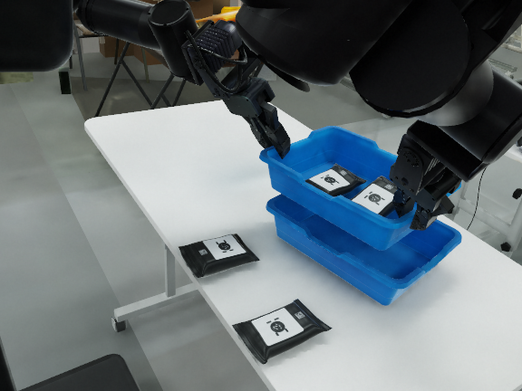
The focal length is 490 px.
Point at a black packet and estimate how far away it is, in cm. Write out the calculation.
Position in the image: (299, 323)
Edge pixels: (273, 310), (292, 347)
Size in the image = sqrt((292 - 273)^2 + (347 - 310)^2) = 42 px
Real size: about 6.8 cm
Depth = focal length * real size / size in the image = 490 * 6.8 / 42 = 79.3 cm
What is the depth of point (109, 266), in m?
1.980
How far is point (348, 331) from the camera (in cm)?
79.1
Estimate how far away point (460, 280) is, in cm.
92.8
